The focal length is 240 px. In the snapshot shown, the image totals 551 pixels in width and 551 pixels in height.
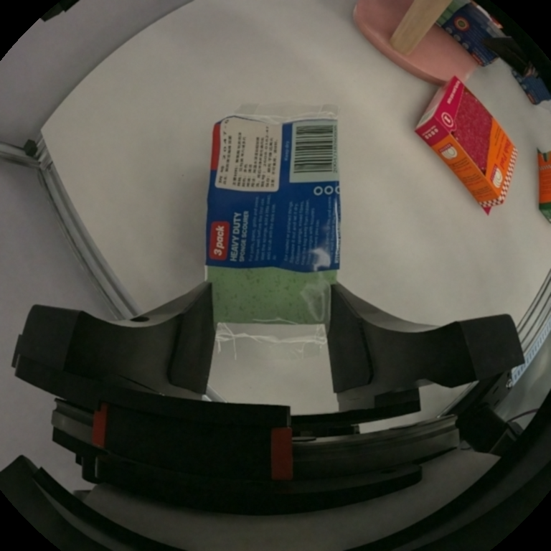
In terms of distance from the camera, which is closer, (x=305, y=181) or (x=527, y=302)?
(x=305, y=181)

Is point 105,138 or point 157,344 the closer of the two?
point 157,344

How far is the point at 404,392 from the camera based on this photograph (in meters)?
0.073

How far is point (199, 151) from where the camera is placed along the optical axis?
0.663ft

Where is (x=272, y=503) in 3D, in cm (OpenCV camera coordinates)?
(0.0, 2.8, 2.0)

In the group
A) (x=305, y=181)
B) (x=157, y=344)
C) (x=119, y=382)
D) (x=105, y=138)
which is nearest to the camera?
(x=119, y=382)

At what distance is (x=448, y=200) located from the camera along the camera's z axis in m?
0.216

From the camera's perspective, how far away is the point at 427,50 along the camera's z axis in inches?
6.63

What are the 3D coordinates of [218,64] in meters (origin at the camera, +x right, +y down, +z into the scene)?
(-0.062, -0.230, 0.187)

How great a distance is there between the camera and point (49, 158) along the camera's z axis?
0.671 feet

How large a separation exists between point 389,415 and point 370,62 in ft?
1.096

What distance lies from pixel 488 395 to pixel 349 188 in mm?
363

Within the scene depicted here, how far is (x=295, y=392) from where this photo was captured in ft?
0.789

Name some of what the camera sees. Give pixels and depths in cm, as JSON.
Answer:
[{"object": "sponge pack", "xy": [287, 318], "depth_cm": 12.8}]

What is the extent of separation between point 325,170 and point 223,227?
0.208 ft

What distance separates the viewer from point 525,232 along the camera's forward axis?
226 millimetres

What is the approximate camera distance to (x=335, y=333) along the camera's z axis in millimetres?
119

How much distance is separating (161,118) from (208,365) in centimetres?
23.9
